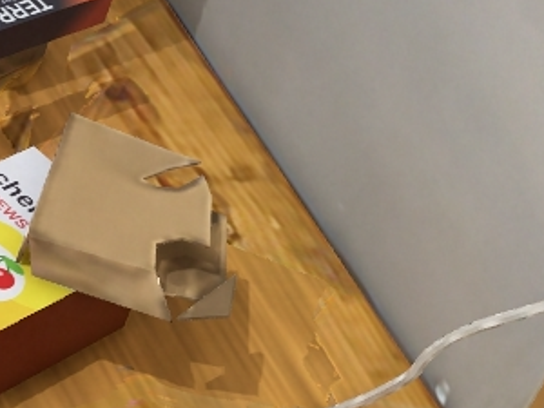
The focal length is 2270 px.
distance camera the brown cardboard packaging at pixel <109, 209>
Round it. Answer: 1.4 m
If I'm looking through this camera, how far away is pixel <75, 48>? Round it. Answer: 1.7 m
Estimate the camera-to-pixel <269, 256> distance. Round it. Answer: 1.6 m
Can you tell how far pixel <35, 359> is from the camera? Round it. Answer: 1.4 m
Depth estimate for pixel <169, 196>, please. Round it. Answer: 1.4 m
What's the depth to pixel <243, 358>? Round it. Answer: 1.5 m
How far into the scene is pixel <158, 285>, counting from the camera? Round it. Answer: 1.4 m
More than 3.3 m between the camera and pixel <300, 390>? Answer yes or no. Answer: No
